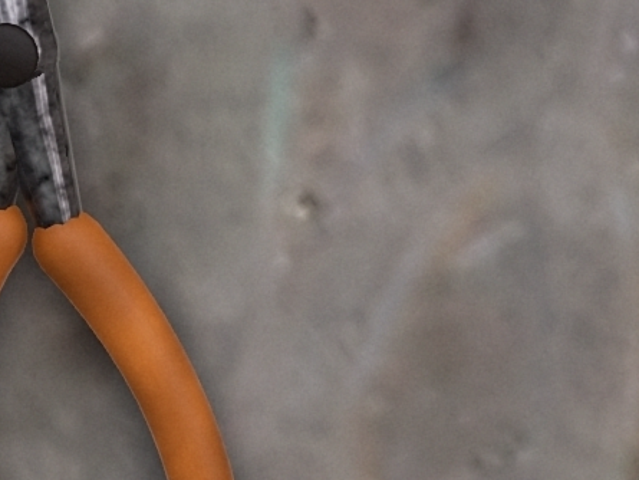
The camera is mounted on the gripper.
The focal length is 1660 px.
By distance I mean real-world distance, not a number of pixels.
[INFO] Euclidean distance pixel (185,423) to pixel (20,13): 7.7 cm
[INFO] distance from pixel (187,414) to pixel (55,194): 4.6 cm
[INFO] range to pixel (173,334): 29.5 cm
